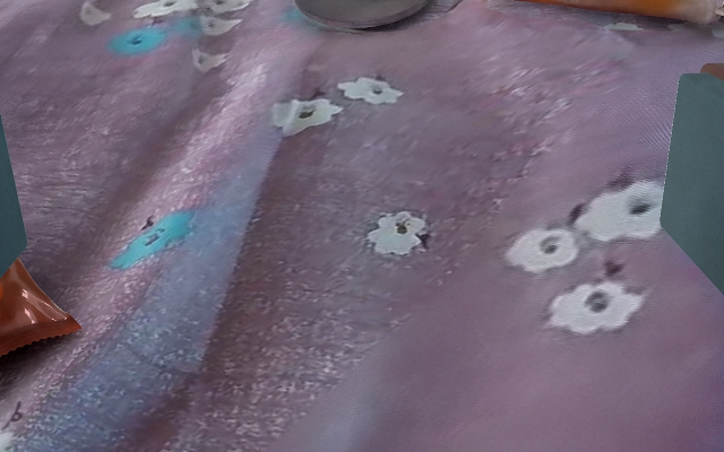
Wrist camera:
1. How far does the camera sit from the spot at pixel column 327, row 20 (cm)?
around 37 centimeters
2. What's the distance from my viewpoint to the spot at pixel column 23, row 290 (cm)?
around 24 centimeters
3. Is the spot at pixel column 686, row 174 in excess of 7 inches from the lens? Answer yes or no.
no
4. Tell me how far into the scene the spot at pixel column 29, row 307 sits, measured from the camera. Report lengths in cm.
around 23 centimeters
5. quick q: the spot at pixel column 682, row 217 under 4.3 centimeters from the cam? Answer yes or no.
no
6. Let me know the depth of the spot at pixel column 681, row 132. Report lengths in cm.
around 9 centimeters
